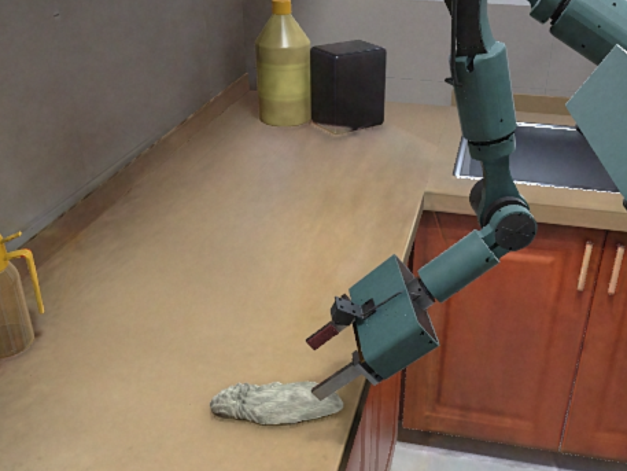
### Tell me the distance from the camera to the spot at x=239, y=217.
1.38 m

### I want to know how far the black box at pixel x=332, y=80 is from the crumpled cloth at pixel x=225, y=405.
1.03 m

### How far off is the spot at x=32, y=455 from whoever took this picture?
0.84 m

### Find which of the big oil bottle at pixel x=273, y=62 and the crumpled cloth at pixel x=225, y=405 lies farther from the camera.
The big oil bottle

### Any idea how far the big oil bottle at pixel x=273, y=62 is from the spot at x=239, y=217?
0.55 m

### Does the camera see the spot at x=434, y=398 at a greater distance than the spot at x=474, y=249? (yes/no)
Yes

